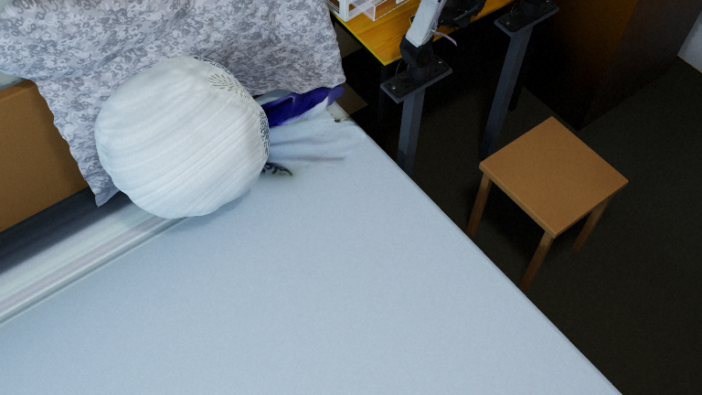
**At what distance from the camera does the point at x=61, y=60 appear, in meters?**
That's 1.73 meters.

**farther from camera: the point at x=26, y=84 than the point at x=578, y=293? True or false?**
False.

**Let me know whether the point at x=646, y=377 is farther from the camera than 1.5 meters. True or false?**
True.

**is the point at x=430, y=52 behind the point at x=568, y=284 depth-wise
True or false?**
False.

**How far away from the viewer does the point at x=601, y=359 sit, in meters?**
Somewhere near 2.37 meters.

**In three-dimensional space, how far apart are the point at x=568, y=284 and the point at x=430, y=52, in meters?**
About 1.05 meters apart.

